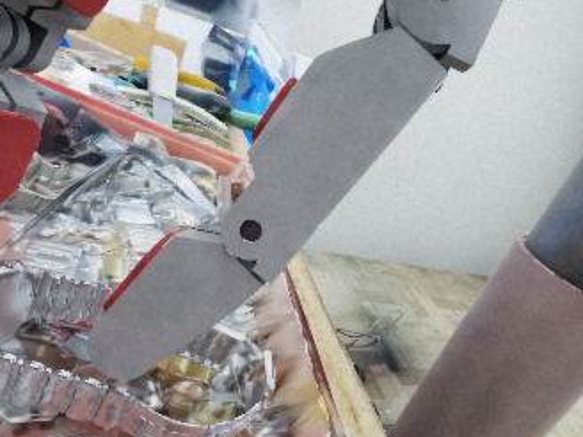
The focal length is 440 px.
sensor-to-white handled knife at (162, 68) distance: 17 inches.
the surface at (528, 308) camera range: 17 inches.
the surface at (194, 246) distance from lens: 5 inches.
